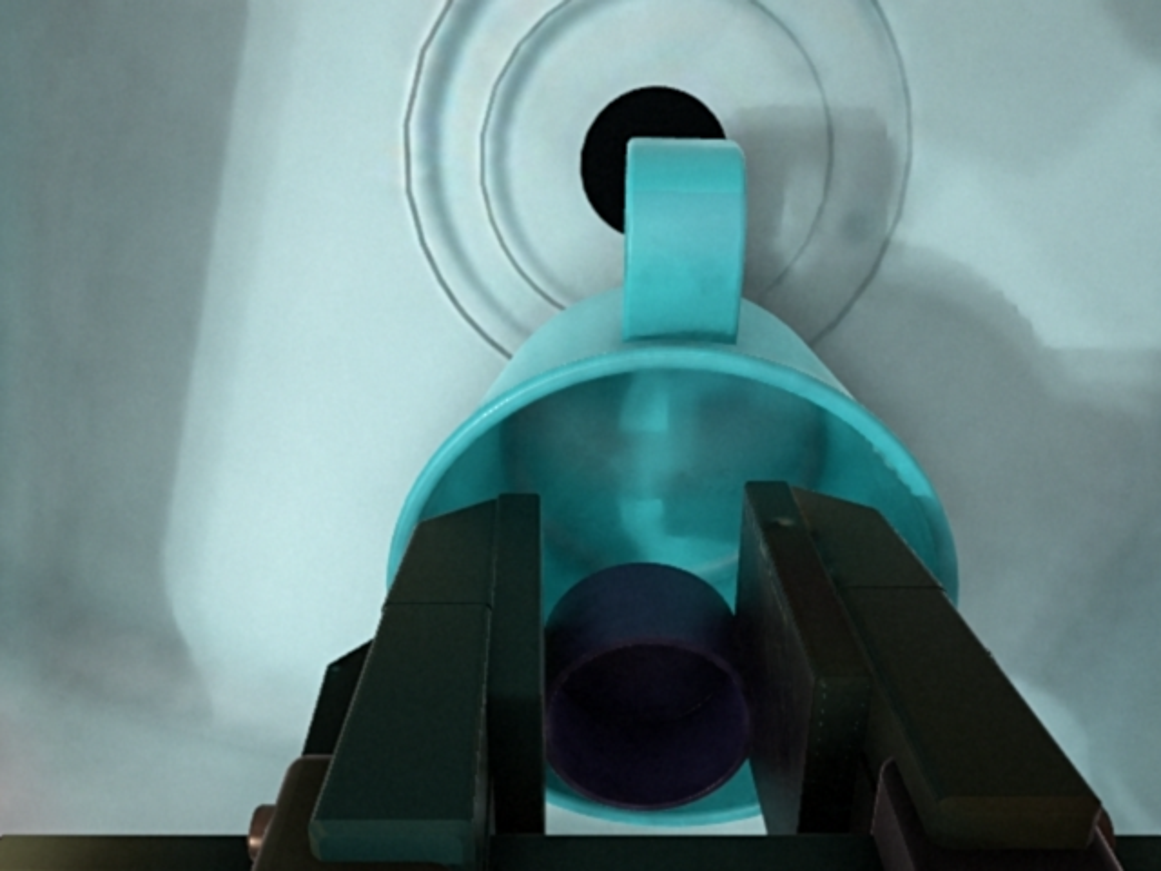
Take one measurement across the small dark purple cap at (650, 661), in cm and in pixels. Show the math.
True span ≈ 2.6 cm
Endpoints: (650, 562), (650, 811)
Apparent span = 811 − 562 = 249 px
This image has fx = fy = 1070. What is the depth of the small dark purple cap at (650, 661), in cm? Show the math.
Depth = focal length × true span ÷ apparent span = 1070 × 2.6 ÷ 249 = 11.2 cm
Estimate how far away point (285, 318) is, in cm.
15.2
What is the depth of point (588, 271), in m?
0.150
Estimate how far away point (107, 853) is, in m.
0.078
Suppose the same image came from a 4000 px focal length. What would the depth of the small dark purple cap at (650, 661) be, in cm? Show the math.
Depth = focal length × true span ÷ apparent span = 4000 × 2.6 ÷ 249 = 41.8 cm
